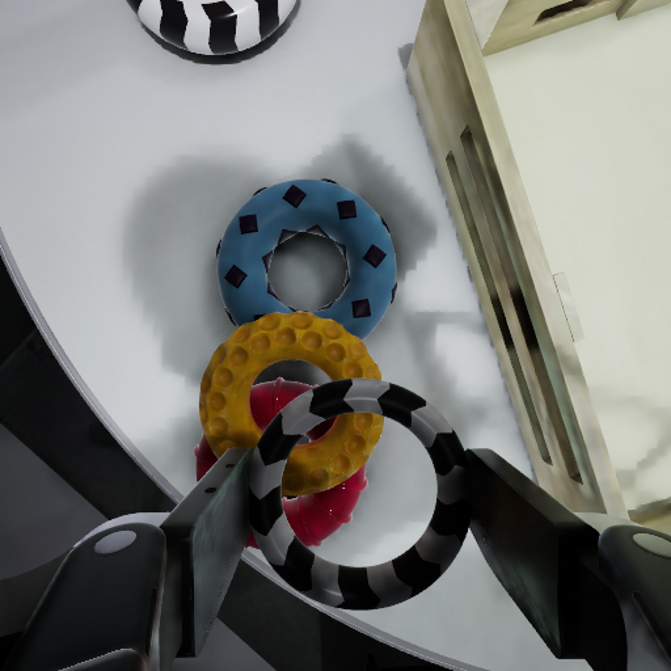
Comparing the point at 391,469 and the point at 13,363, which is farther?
the point at 13,363

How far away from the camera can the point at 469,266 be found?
0.606 feet

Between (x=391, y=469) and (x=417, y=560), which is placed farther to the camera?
(x=391, y=469)

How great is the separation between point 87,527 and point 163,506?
0.858 ft

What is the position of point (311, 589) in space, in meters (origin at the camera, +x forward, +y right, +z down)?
(0.080, -0.006, 0.064)

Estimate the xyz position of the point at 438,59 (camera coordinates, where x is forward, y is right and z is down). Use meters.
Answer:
(0.149, 0.048, -0.129)

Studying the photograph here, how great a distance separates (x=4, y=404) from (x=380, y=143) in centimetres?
178.3

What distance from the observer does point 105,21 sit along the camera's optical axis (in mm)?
185

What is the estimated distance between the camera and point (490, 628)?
0.19 meters

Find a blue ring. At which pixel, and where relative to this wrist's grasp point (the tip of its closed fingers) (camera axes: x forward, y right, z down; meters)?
(374,241), offset (0.068, 0.013, -0.088)

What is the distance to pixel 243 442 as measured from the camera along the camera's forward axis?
145mm

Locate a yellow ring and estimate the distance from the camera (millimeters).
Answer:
[309, 340], 141 millimeters

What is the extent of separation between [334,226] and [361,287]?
0.113 ft

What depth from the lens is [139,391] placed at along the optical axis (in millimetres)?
190

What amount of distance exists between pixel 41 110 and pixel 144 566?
26.4cm

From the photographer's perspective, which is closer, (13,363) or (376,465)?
(376,465)

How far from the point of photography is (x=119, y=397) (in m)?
0.19

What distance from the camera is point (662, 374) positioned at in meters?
0.19

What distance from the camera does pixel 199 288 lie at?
0.19 metres
